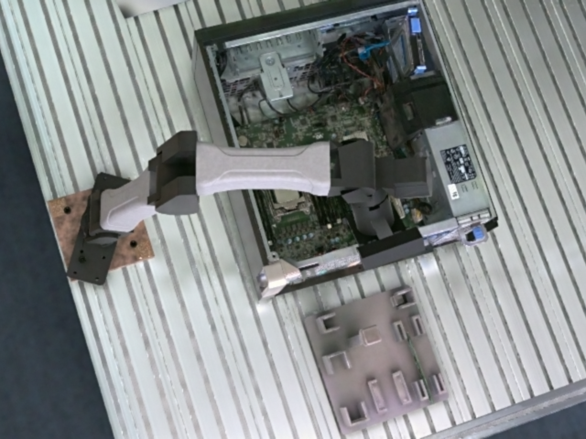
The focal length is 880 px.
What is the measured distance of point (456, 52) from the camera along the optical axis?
5.794 feet

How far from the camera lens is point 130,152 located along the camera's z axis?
64.14 inches

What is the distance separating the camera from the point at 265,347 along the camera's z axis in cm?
159.9

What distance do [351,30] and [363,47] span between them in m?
0.064

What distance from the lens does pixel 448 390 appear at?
1618mm

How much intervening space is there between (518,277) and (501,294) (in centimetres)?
4.8

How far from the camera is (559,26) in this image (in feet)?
5.942

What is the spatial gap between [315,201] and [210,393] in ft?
1.300

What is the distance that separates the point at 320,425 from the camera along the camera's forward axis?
1.572 metres

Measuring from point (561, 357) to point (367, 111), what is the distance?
591mm

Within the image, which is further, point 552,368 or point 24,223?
point 24,223

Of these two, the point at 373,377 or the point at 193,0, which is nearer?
the point at 373,377

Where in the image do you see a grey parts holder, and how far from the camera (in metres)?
[379, 324], 1.618 metres

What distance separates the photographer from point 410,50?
1.570m

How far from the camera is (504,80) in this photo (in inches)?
69.57

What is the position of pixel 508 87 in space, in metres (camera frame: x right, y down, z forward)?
(0.428, -0.263, 1.766)

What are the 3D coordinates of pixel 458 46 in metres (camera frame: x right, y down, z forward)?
(0.329, -0.346, 1.770)

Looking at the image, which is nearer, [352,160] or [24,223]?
[352,160]
